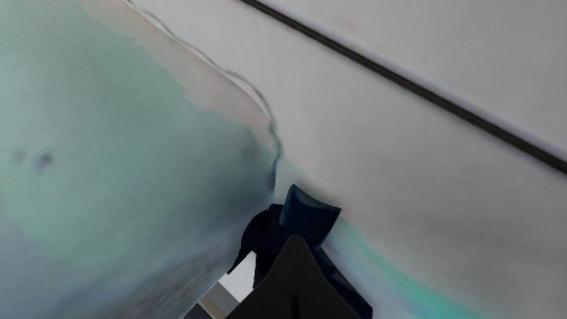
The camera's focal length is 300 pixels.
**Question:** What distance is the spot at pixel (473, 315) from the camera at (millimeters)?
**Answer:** 100 mm.

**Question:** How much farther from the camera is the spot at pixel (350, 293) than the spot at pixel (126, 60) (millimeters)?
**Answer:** 37 mm.

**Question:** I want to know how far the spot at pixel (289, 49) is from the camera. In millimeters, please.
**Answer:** 83 mm.

